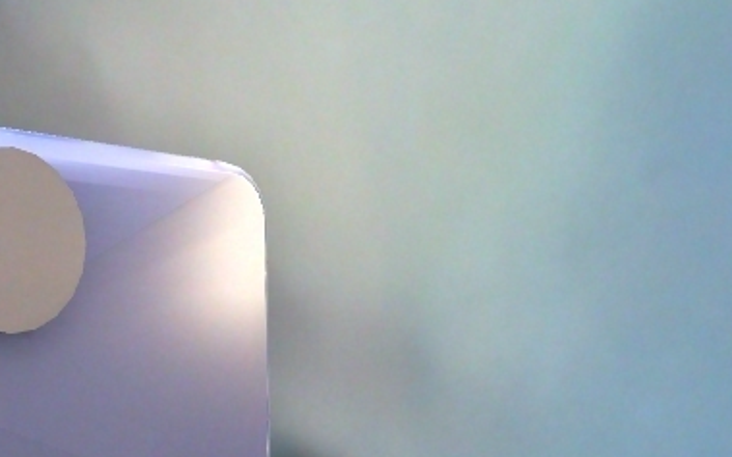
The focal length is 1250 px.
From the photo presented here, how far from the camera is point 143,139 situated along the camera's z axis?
0.289m

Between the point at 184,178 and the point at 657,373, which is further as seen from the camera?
the point at 657,373

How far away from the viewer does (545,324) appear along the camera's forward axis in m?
0.263

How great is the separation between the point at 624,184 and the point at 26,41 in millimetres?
143

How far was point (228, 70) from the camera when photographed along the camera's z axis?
0.913 feet

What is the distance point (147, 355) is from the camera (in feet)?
0.692

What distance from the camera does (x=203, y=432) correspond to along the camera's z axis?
220 millimetres

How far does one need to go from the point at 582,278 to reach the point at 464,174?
0.033m

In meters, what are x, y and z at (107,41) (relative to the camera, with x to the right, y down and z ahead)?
(-0.059, -0.043, 0.288)

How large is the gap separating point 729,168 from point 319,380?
101 mm

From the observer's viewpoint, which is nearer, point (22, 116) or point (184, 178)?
point (184, 178)

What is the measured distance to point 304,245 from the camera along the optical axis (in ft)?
0.917

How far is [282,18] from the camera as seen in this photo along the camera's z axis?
0.272 metres

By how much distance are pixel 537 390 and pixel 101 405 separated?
0.102 meters

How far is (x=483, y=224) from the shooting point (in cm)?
26.4

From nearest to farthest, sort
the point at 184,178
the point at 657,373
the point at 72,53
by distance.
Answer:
the point at 184,178 < the point at 657,373 < the point at 72,53

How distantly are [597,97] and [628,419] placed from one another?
2.64 inches

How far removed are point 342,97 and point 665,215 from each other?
0.237ft

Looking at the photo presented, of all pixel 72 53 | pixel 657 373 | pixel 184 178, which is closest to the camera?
pixel 184 178

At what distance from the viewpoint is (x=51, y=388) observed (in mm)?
195

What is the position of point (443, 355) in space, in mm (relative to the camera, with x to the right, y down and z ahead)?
(17, 28, 273)

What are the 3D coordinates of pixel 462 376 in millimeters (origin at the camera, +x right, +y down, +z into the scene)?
(21, 32, 272)
